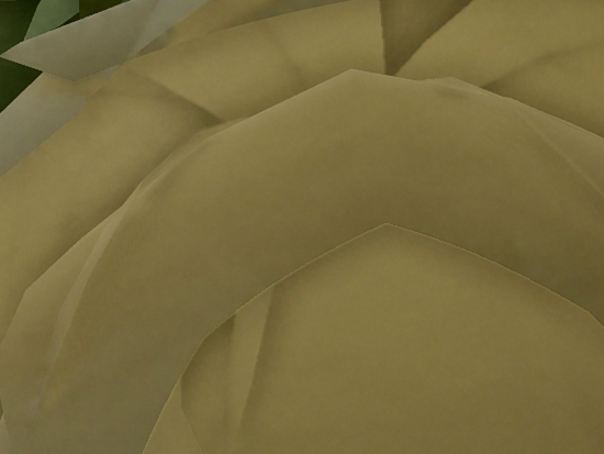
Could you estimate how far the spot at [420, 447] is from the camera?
19 millimeters.
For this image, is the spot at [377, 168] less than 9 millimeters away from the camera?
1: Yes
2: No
2
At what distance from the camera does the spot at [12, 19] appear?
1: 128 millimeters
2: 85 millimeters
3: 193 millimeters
2
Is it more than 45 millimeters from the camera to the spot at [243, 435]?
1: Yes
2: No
2
